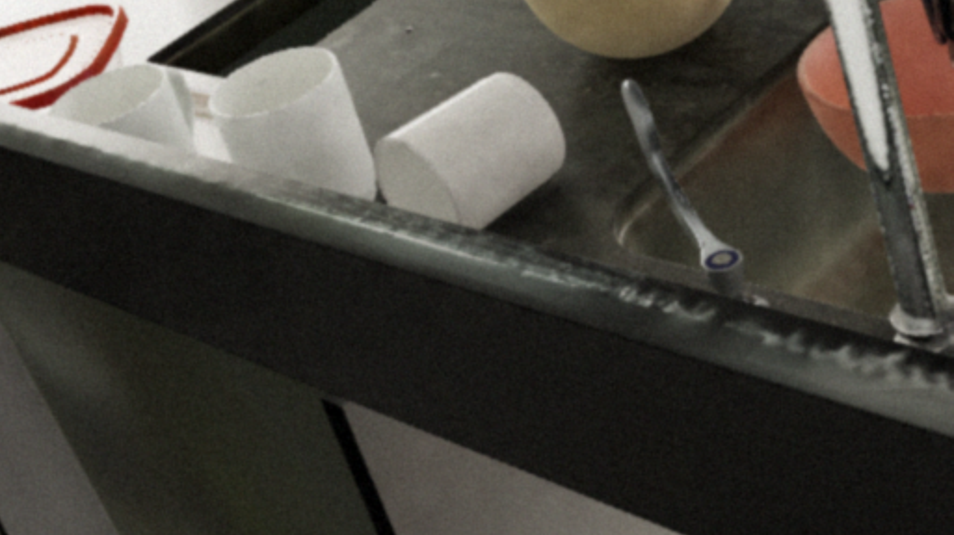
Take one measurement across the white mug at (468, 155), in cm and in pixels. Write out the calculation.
True size ~ 6.9 cm
Opposite edges: (438, 104), (503, 213)
Apparent size = sqrt((503 - 438)**2 + (213 - 104)**2) = 127 px
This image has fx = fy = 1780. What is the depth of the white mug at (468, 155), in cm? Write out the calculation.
Distance = focal length * true size / apparent size = 1780 * 6.9 / 127 = 96.7 cm
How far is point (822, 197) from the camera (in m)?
1.07
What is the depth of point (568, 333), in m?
0.71
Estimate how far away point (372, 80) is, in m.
1.20
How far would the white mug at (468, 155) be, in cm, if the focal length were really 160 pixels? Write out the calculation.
Distance = focal length * true size / apparent size = 160 * 6.9 / 127 = 8.7 cm
